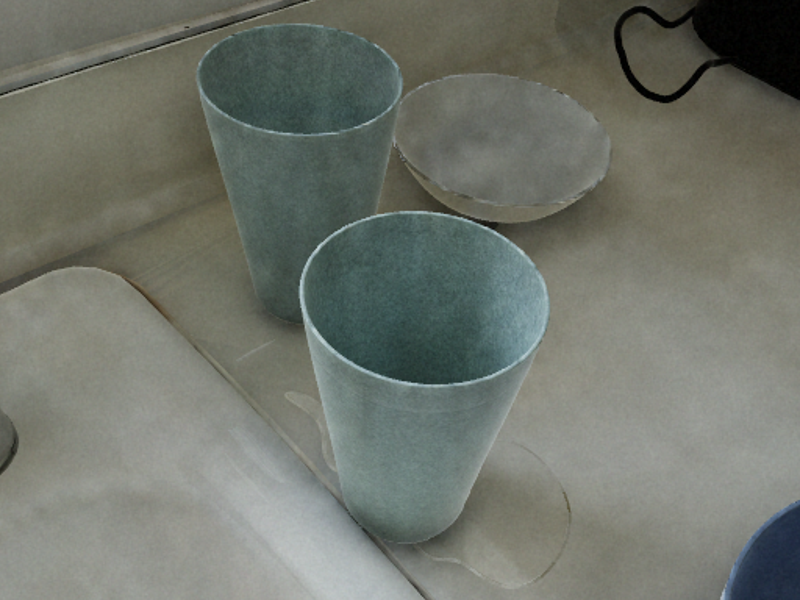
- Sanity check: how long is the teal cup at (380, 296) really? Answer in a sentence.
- Based on the photo, the length of the teal cup at (380, 296) is estimated at 4.6 in.
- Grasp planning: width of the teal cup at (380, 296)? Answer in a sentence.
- The real-world width of the teal cup at (380, 296) is close to 3.2 in.
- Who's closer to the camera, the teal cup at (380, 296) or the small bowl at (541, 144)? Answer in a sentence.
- Of the small bowl at (541, 144) and the teal cup at (380, 296), the one nearer the lens is the teal cup.
